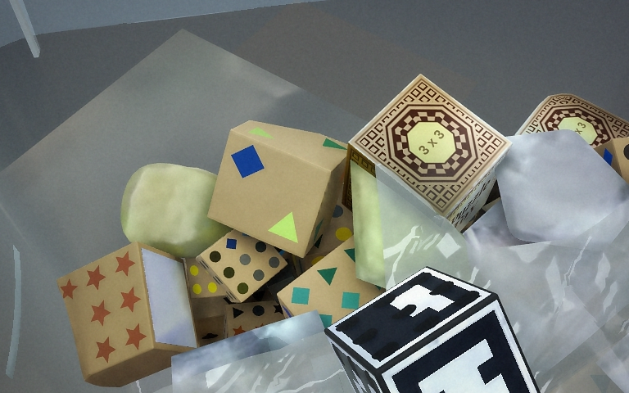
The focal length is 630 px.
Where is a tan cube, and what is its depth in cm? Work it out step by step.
Location: (274, 201)
Opposite edges: (259, 239), (295, 129)
Size in the image = sqrt((295 - 259)^2 + (239 - 129)^2) = 116 px
True size ≈ 7.0 cm
Depth = focal length * true size / size in the image = 630 * 7.0 / 116 = 38.0 cm
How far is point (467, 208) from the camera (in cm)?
34.8
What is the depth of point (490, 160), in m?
0.332
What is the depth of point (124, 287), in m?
0.343
